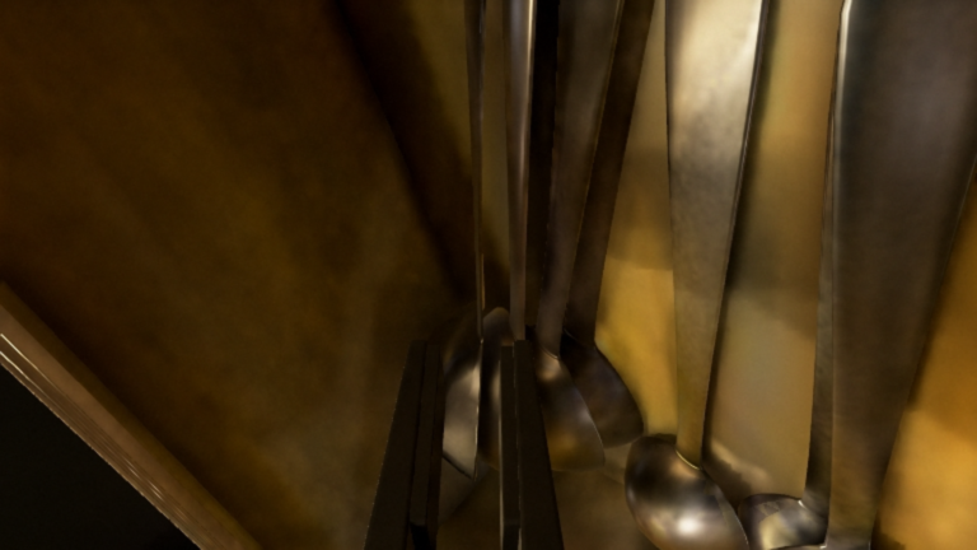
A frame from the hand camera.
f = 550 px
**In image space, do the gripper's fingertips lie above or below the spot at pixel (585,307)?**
below

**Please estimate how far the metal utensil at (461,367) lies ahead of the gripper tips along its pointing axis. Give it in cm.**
~3.4 cm

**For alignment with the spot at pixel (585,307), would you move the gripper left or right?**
right

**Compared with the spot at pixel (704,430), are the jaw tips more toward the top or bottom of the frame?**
top

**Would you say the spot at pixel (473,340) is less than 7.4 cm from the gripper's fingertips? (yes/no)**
yes

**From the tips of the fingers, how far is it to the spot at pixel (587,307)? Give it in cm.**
~6.3 cm

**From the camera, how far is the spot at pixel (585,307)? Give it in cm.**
~18.3 cm

